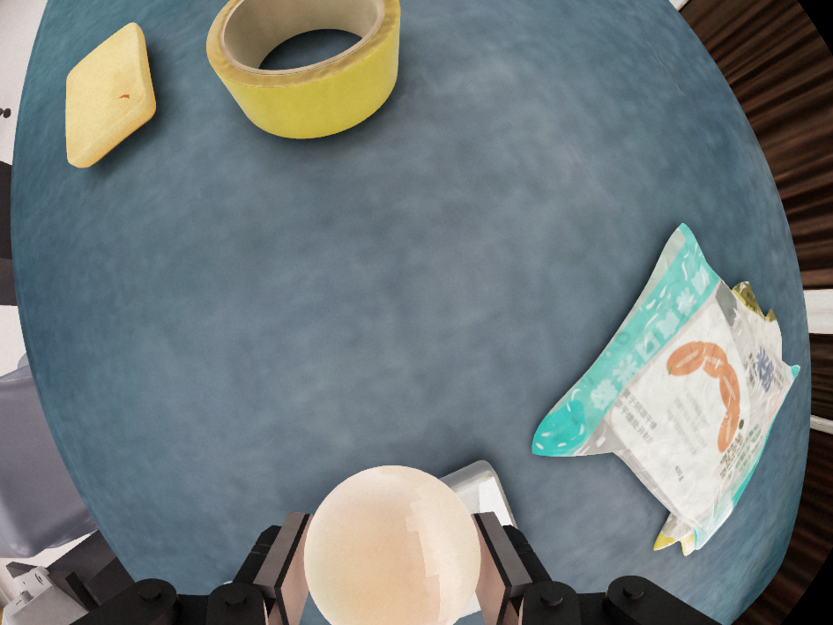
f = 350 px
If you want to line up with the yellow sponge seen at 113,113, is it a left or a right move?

Left.

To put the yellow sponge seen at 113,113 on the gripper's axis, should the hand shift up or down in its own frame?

Up.

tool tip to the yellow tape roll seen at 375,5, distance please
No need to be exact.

Roughly 0.24 m.

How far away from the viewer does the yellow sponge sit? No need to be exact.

Roughly 0.15 m.

